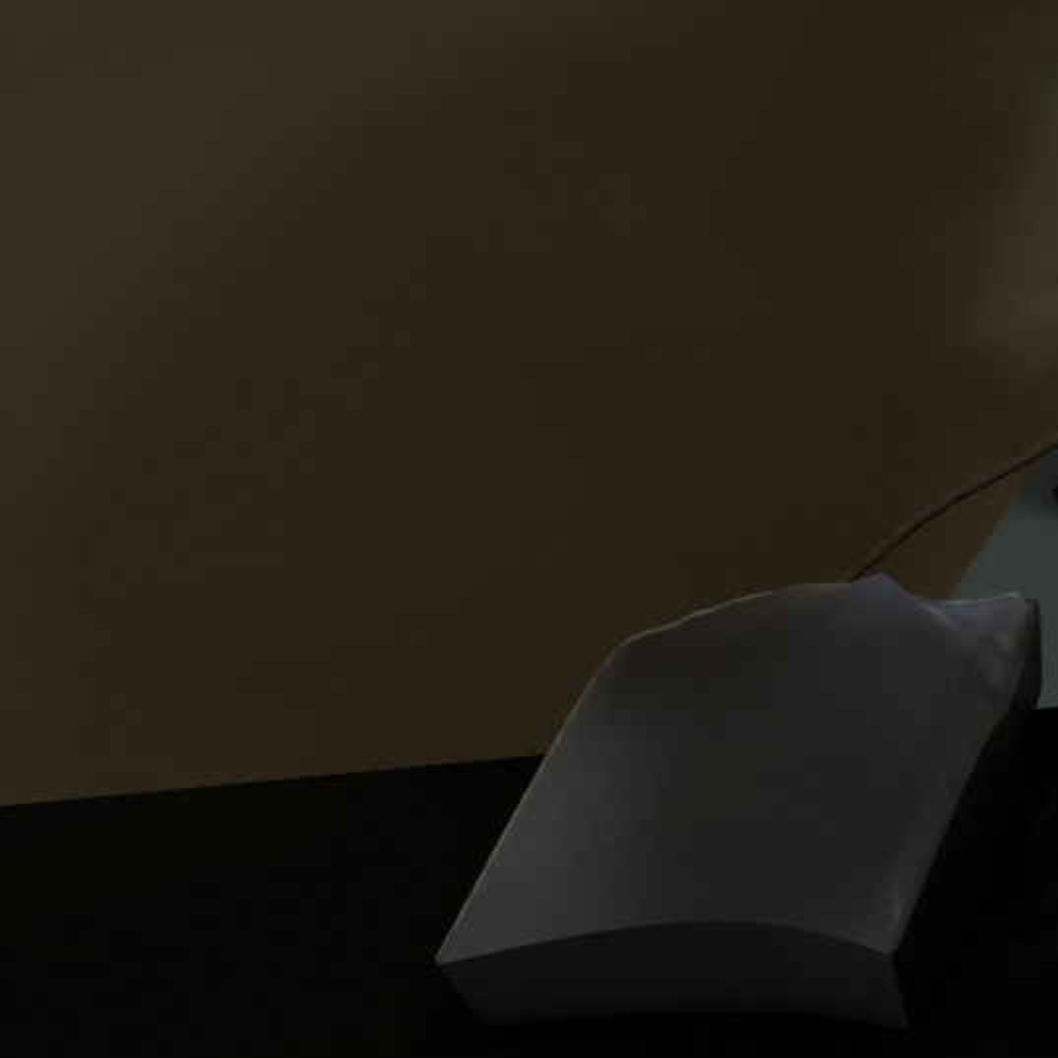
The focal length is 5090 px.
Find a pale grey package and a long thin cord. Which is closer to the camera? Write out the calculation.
Pale grey package: pixel (808, 737), depth ≈ 164.4 cm
Long thin cord: pixel (1043, 446), depth ≈ 191.9 cm
Compare the depths: 164.4 < 191.9
Closer: pale grey package
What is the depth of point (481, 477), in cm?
345.5
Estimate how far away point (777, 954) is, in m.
1.606
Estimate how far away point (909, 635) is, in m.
1.669
